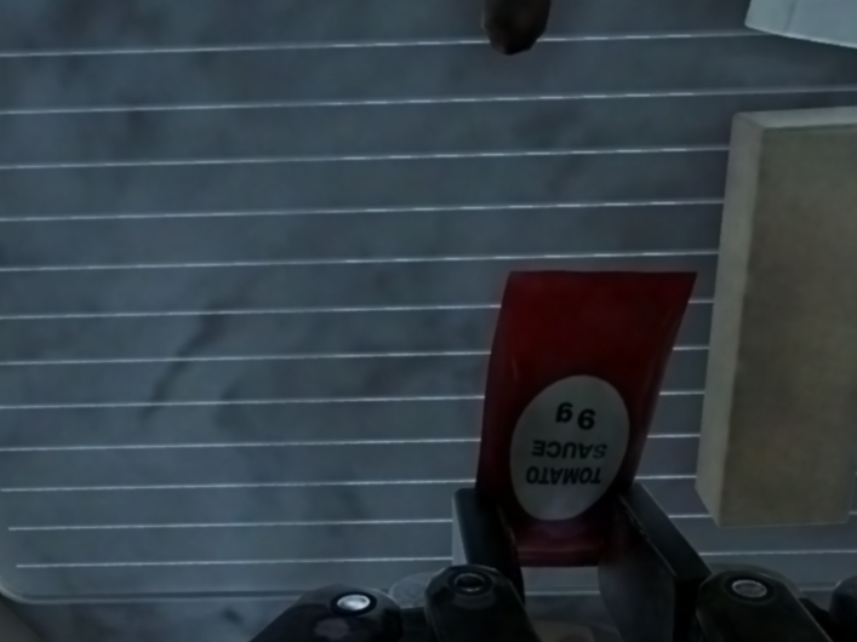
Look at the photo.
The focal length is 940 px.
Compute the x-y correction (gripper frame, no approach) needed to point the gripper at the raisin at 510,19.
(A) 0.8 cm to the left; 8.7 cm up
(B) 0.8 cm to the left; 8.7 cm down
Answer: (A)
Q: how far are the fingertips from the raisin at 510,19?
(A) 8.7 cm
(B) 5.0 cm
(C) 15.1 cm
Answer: (A)
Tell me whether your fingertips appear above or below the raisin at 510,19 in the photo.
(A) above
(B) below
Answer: (B)
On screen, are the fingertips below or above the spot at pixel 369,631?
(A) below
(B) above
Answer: (B)
